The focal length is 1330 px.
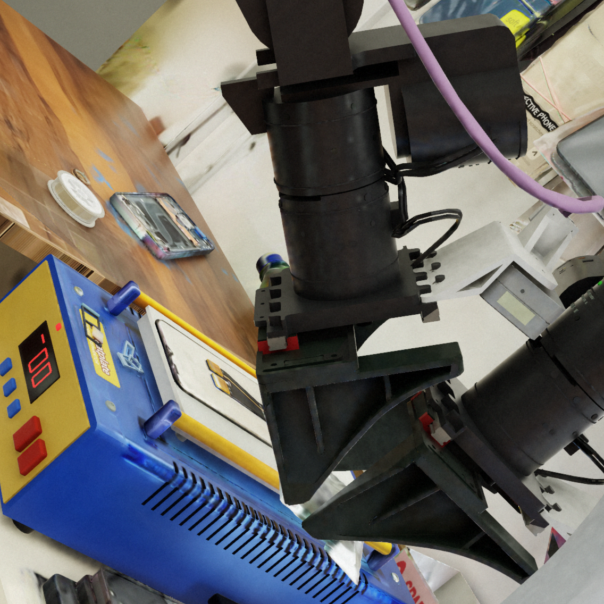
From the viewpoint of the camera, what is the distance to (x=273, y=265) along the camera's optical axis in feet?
4.273

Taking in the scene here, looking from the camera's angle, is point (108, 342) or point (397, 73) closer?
point (397, 73)

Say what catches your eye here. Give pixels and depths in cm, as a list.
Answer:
- open phone (155, 219): 120.4 cm
- phone screen (223, 379): 89.5 cm
- white wire spool (86, 201): 106.4 cm

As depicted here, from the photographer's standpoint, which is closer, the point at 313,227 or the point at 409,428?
the point at 313,227

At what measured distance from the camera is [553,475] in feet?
2.471

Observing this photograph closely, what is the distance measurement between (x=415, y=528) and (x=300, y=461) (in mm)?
75

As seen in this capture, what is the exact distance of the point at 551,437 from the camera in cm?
70.8

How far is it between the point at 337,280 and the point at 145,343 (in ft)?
0.787

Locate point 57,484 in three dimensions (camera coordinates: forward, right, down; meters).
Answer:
(0.768, -0.141, 0.105)

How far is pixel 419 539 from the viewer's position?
0.703m

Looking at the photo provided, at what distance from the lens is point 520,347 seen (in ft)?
2.386

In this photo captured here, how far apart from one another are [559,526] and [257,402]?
26.4 cm

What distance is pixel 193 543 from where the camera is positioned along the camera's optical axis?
2.738 ft

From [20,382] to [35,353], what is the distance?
0.020 m

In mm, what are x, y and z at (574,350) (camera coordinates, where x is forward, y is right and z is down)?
(698, 143, 25)

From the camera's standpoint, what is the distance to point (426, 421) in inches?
27.50

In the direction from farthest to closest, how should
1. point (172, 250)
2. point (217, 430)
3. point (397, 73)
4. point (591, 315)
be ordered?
1. point (172, 250)
2. point (217, 430)
3. point (591, 315)
4. point (397, 73)

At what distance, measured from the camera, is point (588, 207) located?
0.630m
